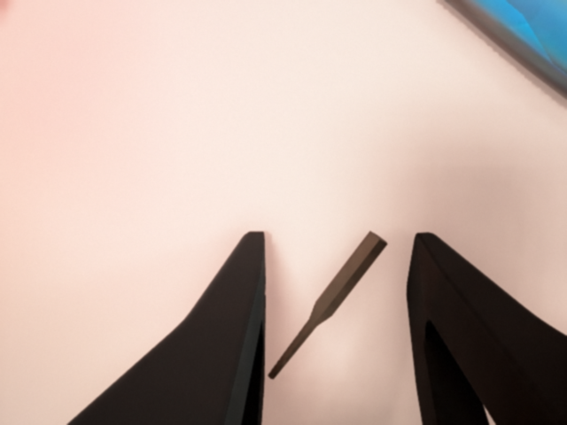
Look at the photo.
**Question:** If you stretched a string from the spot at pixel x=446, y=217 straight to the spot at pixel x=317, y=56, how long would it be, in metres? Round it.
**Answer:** I get 0.04 metres.

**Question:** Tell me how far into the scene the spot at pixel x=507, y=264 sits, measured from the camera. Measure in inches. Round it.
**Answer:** I'd estimate 4 inches.

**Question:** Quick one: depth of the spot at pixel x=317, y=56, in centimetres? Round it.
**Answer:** Roughly 10 centimetres from the viewpoint.

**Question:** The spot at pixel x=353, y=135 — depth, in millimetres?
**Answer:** Its depth is about 107 millimetres.

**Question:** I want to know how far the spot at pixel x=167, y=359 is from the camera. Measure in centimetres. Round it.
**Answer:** Depth: 6 centimetres.

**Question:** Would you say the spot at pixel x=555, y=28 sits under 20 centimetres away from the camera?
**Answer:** Yes

